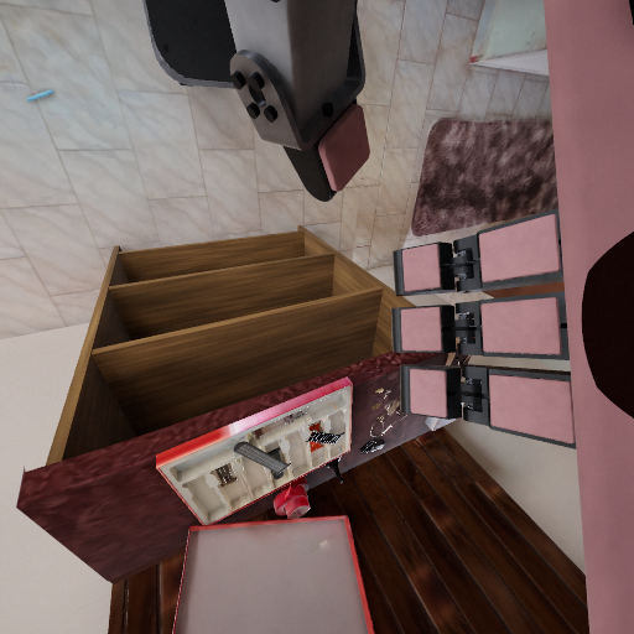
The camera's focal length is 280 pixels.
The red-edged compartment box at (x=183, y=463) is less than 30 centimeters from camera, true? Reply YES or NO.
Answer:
NO
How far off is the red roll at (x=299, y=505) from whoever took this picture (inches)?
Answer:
22.8 inches
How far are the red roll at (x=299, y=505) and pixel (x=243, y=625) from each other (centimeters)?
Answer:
18.5 centimeters
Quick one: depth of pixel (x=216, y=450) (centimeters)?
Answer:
46.5 centimeters
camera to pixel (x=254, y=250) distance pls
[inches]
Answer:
52.6 inches
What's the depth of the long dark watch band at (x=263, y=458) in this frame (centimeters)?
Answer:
50.1 centimeters
